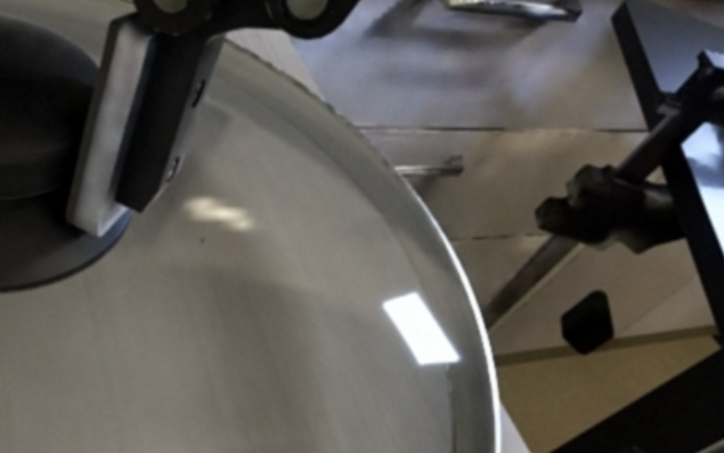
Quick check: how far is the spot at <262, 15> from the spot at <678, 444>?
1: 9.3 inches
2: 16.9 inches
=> 2
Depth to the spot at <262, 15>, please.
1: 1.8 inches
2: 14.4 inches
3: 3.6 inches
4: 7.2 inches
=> 3
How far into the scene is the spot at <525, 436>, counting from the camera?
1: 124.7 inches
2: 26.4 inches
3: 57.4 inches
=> 3
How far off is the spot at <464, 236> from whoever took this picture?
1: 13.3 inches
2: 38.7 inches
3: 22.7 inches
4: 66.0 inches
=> 2
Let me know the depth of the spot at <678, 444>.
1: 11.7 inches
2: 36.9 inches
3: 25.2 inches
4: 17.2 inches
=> 4
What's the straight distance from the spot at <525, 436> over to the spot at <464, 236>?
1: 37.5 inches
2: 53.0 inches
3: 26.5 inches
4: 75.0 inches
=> 3
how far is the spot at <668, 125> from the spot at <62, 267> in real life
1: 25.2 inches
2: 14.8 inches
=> 2
